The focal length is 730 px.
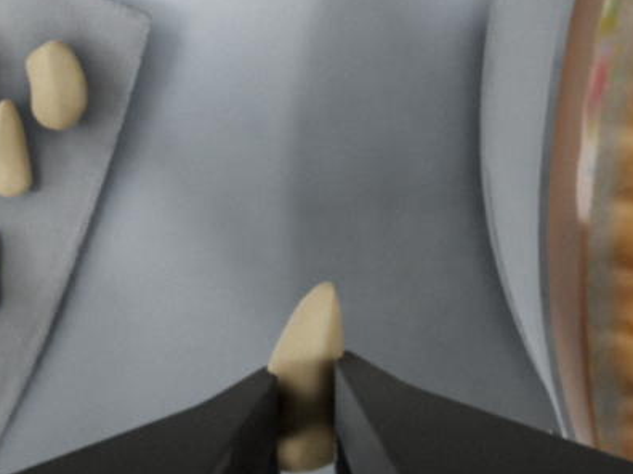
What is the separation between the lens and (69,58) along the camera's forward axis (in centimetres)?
22.6

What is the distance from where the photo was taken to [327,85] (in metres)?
0.246

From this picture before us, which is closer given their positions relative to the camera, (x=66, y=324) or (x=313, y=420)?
(x=313, y=420)

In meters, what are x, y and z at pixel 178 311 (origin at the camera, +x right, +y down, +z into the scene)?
(-0.052, 0.028, 0.274)

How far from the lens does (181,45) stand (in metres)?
0.242

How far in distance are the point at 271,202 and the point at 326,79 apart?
47 millimetres

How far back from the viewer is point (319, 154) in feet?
0.833

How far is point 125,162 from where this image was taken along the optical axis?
255 millimetres

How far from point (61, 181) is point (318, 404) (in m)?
0.175

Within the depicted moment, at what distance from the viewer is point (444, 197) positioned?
25.9 centimetres

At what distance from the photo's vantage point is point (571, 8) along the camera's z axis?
0.488 feet

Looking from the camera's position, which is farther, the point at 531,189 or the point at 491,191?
the point at 491,191

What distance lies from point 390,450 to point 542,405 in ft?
0.831

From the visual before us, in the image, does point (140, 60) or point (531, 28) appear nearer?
point (531, 28)

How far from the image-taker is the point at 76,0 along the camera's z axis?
228 mm

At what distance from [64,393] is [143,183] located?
9.3 centimetres

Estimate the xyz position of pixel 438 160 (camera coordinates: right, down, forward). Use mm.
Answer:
(43, -27, 254)
